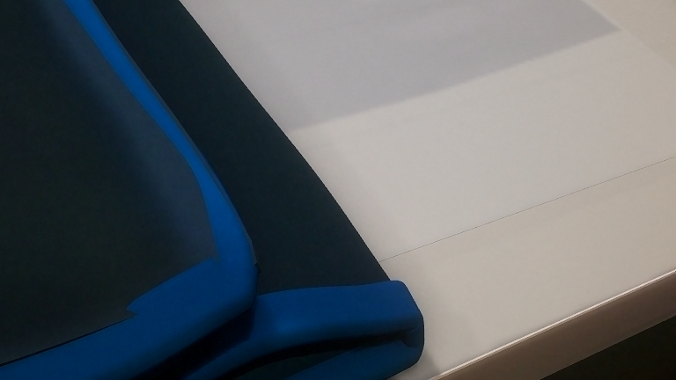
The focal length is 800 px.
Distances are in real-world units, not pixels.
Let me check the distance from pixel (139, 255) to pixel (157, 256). About 0.3 cm apart.
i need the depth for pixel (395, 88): About 24.2 cm.
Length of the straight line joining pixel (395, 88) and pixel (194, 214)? Roughly 11.0 cm.
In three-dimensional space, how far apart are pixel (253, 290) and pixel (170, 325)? ~1.5 cm
